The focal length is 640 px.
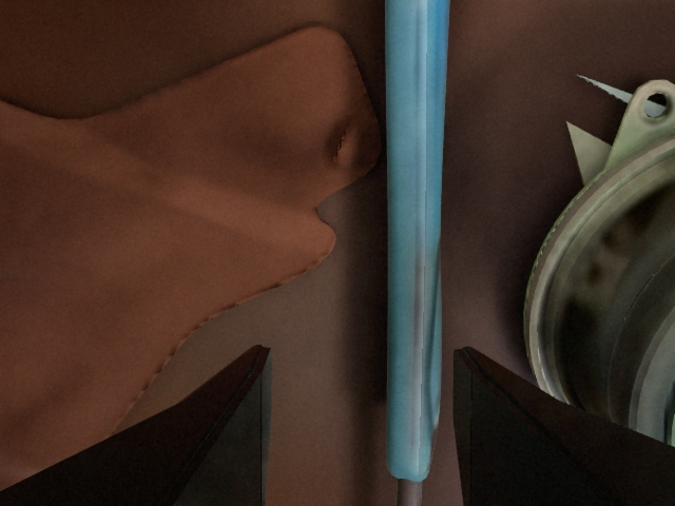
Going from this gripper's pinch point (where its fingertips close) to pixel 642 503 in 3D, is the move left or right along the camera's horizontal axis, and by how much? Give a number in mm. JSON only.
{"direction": "right", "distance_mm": 17}

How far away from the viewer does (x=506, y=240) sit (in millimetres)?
127

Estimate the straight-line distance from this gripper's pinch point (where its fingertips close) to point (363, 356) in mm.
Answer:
39

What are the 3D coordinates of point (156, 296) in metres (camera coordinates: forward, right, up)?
(0.131, -0.037, -0.009)

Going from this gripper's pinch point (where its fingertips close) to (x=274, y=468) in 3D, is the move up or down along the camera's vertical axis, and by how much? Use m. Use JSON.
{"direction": "down", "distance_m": 0.022}

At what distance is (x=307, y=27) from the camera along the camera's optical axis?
4.44 inches

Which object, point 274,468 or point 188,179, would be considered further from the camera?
point 274,468

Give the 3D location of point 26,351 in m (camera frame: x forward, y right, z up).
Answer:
(0.136, -0.066, -0.021)

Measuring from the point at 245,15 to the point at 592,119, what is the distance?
66 mm

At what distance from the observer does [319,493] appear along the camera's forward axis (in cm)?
15.0

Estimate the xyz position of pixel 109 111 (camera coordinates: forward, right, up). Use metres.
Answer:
(0.119, -0.043, 0.026)

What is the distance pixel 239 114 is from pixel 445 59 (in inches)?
1.48

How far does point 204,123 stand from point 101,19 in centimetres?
2.6

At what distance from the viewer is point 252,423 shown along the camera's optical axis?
0.077 m

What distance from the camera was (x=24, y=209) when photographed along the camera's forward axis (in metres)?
0.121

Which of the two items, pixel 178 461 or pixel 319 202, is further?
pixel 319 202

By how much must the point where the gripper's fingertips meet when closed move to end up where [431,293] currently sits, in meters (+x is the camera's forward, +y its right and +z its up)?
(0.017, 0.013, 0.021)

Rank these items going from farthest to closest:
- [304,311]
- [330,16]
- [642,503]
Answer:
1. [304,311]
2. [330,16]
3. [642,503]

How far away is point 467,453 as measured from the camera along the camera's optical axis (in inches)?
3.35

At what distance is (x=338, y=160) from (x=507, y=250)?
1.54 inches

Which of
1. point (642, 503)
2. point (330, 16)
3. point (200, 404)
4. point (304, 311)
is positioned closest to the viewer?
point (642, 503)

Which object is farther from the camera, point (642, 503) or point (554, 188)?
point (554, 188)

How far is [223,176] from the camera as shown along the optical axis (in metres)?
0.121

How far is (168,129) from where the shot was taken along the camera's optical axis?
118 millimetres

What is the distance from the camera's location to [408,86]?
0.335 feet

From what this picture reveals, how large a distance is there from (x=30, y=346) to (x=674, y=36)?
5.50 inches

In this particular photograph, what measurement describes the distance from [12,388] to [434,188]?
4.03 inches
